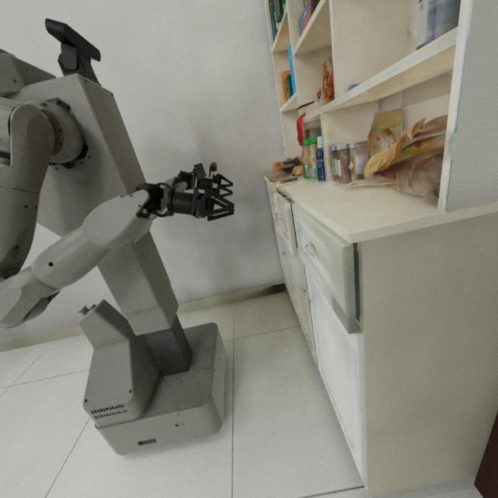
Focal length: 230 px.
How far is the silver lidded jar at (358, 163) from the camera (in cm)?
68.4
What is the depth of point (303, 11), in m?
0.850
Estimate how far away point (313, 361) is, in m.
1.251
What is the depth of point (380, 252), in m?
0.409
